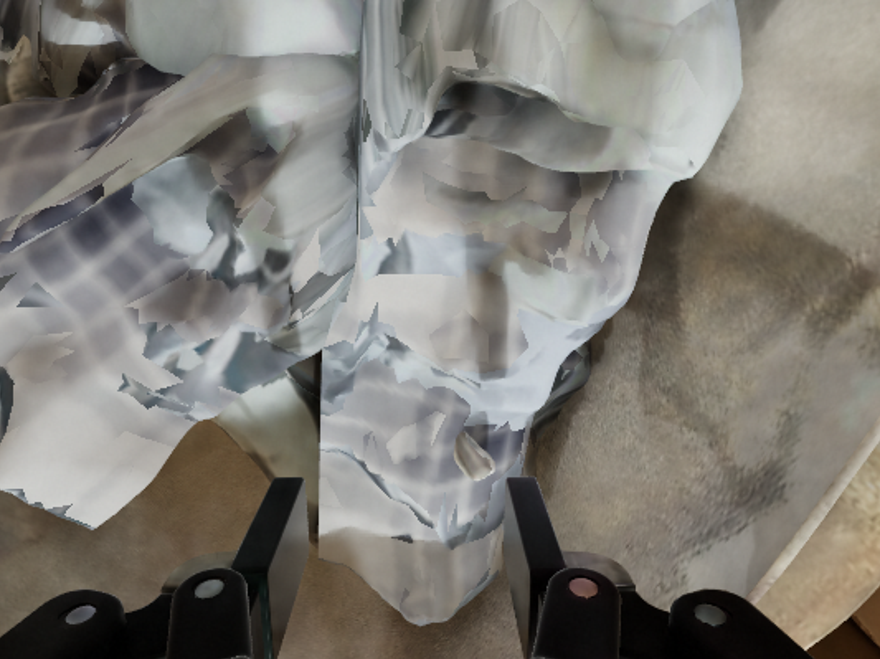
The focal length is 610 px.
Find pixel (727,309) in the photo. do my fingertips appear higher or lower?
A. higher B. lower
B
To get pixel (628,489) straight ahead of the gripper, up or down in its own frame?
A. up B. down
B
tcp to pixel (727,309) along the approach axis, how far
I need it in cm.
1.2 cm
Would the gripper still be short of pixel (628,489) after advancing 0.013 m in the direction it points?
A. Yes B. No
A
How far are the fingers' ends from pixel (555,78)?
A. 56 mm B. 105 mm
B
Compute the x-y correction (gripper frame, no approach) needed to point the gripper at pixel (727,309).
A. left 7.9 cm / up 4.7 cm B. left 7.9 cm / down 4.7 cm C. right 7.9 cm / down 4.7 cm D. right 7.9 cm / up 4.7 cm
D
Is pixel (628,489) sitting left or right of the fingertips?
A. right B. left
A
